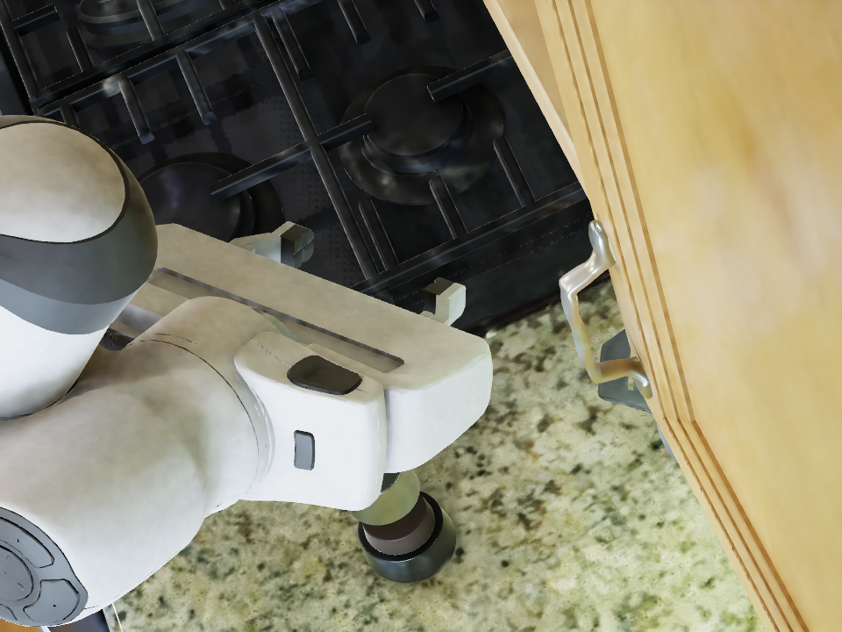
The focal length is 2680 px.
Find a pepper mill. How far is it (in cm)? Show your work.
Location: (390, 544)
Edges: (365, 557), (448, 515)
Size in the image = sqrt((448 - 365)^2 + (557 - 515)^2) = 93 px
True size ≈ 5.8 cm
Distance = focal length * true size / size in the image = 2680 * 5.8 / 93 = 167.1 cm
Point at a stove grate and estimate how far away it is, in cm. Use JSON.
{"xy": [310, 148], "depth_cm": 183.6}
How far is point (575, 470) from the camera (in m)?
1.720
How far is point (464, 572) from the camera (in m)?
1.697
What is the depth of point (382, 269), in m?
1.828
